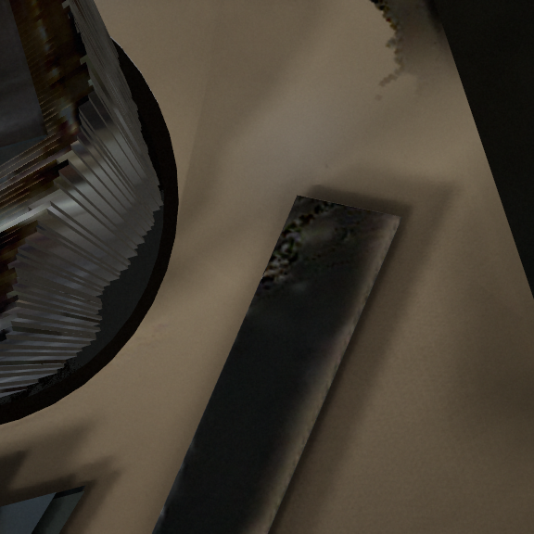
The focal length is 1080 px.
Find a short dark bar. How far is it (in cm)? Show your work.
Location: (268, 413)
Opposite edges: (229, 354), (326, 396)
Size in pixels = sqrt((326 - 229)^2 + (396 - 354)^2) = 106 px
True size: about 2.4 cm
Depth = focal length * true size / size in pixels = 1080 * 2.4 / 106 = 24.5 cm
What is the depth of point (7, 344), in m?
0.20
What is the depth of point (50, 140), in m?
0.17
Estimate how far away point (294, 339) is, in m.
0.24
